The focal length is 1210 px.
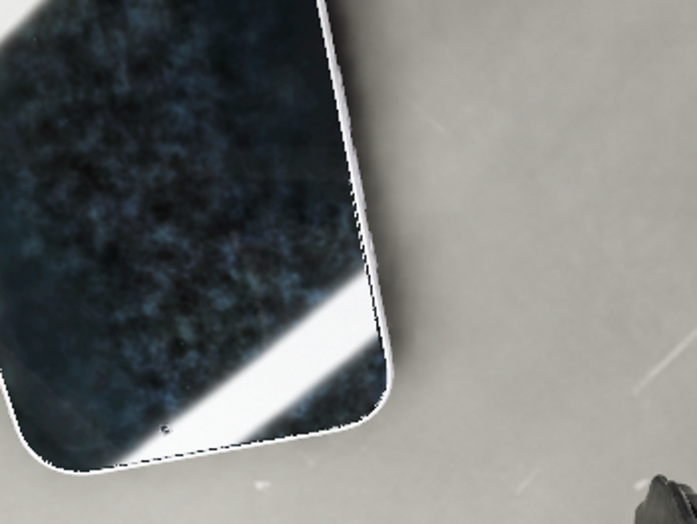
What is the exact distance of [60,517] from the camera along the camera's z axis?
24.7cm

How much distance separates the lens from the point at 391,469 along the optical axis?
0.799 ft

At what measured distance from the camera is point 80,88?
7.83 inches

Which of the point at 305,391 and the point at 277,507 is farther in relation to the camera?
the point at 277,507

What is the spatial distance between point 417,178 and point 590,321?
4.5cm

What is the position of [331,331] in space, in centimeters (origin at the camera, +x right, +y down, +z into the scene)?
(-0.3, 1.3, 21.8)

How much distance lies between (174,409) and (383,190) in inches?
2.20

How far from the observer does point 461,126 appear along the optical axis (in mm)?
214

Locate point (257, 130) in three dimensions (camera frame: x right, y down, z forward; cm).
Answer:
(-1.5, -2.2, 20.3)

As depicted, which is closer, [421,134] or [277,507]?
[421,134]

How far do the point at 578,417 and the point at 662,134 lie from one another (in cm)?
6.0

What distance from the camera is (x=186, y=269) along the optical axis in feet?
0.696

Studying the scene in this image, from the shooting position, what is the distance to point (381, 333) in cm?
21.8

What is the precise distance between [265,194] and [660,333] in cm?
8.2

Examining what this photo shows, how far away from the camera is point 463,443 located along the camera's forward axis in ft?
0.791

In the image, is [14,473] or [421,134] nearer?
[421,134]

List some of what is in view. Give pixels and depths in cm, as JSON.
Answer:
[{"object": "black phone", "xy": [106, 126], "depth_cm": 20.2}]

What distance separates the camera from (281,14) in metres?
0.195
